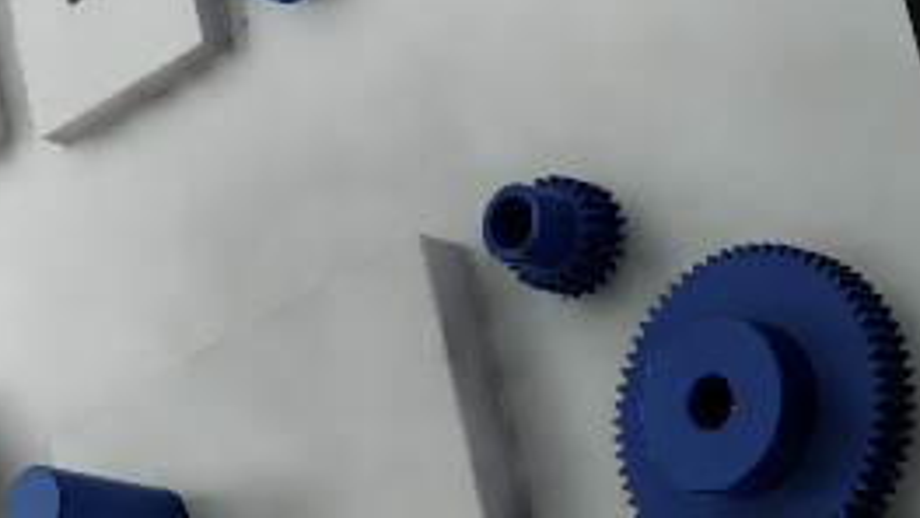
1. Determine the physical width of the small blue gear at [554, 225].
I'd put it at 27 millimetres.
